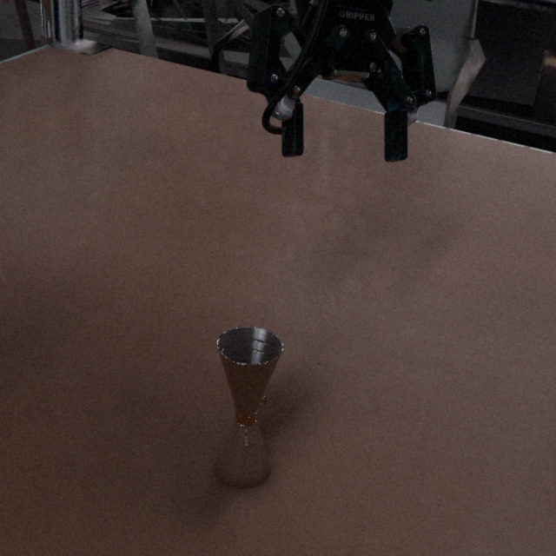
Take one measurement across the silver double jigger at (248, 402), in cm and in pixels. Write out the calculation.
Real size ≈ 12.4 cm
Edges: (247, 488), (250, 326)
Size in pixels = √((250 - 247)² + (488 - 326)²) = 162 px
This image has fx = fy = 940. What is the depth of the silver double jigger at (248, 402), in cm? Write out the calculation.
Distance from the camera = focal length · real size / size in pixels = 940 · 12.4 / 162 = 72.0 cm
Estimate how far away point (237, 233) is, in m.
1.059
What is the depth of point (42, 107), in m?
1.349
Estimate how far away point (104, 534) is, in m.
0.661
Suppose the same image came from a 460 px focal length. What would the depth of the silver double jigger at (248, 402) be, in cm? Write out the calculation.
Distance from the camera = focal length · real size / size in pixels = 460 · 12.4 / 162 = 35.2 cm
